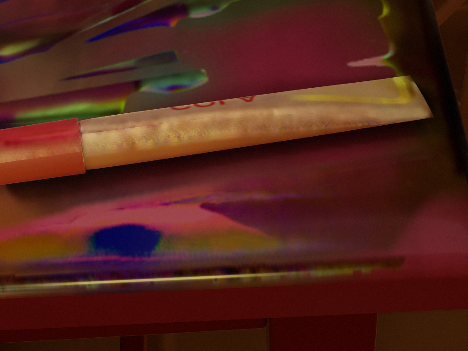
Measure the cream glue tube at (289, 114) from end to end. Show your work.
Real span ≈ 14.1 cm
Edges: (82, 145), (422, 95)
Span in the image = sqrt((422 - 82)^2 + (145 - 95)^2) = 344 px
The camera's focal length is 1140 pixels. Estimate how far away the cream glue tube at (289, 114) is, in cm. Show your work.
Distance = focal length * real span / span in the image = 1140 * 14.1 / 344 = 46.7 cm
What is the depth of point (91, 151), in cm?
44.4
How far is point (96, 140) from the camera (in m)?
0.444
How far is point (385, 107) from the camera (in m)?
0.463
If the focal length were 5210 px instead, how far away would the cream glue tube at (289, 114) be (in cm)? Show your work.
Distance = focal length * real span / span in the image = 5210 * 14.1 / 344 = 213.5 cm
